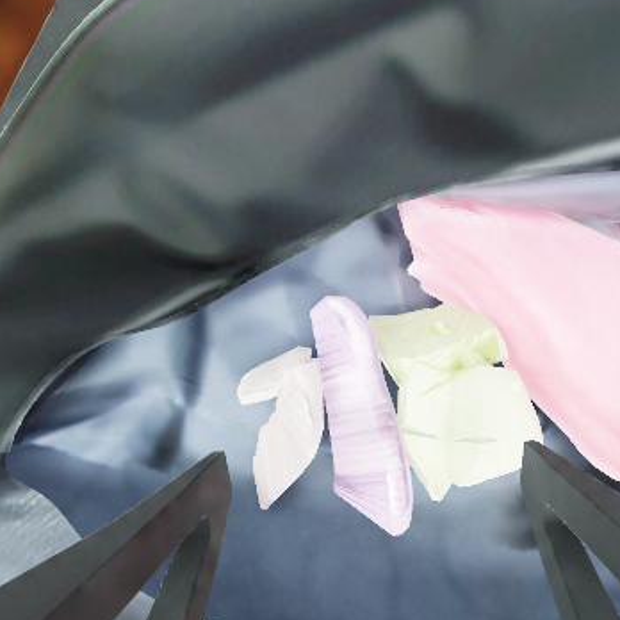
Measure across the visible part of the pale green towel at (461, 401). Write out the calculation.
True span: about 9.9 cm
Opposite edges: (436, 307), (483, 480)
Span in the image = sqrt((483 - 436)^2 + (480 - 307)^2) = 179 px
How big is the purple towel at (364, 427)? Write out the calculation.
True span: about 11.2 cm
Opposite edges: (347, 297), (378, 525)
Span in the image = sqrt((378 - 347)^2 + (525 - 297)^2) = 230 px
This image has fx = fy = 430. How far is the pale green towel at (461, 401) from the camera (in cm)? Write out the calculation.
Depth = focal length * true span / span in the image = 430 * 9.9 / 179 = 23.8 cm
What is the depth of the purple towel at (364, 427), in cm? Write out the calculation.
Depth = focal length * true span / span in the image = 430 * 11.2 / 230 = 20.9 cm
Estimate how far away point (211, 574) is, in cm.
9.6
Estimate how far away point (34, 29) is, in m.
0.461
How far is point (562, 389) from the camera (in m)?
0.230
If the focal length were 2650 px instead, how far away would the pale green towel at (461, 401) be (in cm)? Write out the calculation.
Depth = focal length * true span / span in the image = 2650 * 9.9 / 179 = 146.6 cm
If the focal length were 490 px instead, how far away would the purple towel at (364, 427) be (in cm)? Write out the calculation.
Depth = focal length * true span / span in the image = 490 * 11.2 / 230 = 23.9 cm
